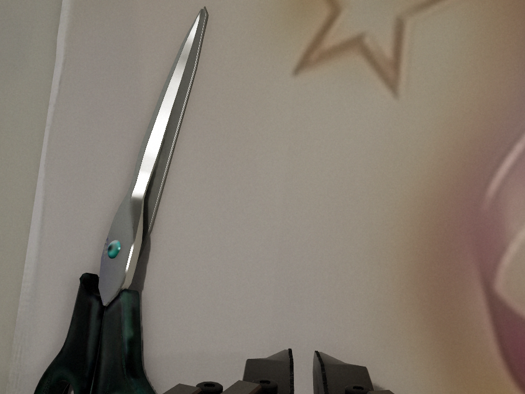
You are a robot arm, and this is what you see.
Still short of the green handled scissors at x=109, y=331 after the jaws advance 11 centimeters straight ahead? Answer yes or no. no
How far ahead of the fingertips, in the direction they point, is the point at x=449, y=167? roughly 2.3 centimeters
how far up or down should you move the gripper, in its own frame, to line up on the point at x=449, y=167? up by 6.2 centimeters
Say whether the arm needs to shift left or right to align with the green handled scissors. left
Quick one: lateral offset from the jaws to the point at x=449, y=167? right by 5.3 centimeters
